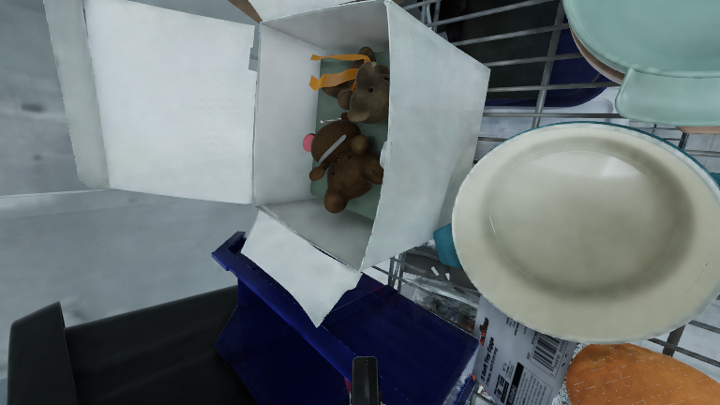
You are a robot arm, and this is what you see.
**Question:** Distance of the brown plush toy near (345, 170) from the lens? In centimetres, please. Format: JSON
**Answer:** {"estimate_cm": 19.6}

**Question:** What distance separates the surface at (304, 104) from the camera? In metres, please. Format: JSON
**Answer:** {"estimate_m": 0.245}

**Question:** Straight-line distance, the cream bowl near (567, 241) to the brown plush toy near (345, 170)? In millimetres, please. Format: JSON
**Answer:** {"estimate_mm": 171}

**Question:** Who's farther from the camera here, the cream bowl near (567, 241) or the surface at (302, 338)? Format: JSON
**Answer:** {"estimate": "surface at (302, 338)"}

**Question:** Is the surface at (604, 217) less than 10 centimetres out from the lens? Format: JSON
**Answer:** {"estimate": false}

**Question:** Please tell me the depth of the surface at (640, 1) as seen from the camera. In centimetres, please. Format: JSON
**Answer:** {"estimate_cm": 14.6}

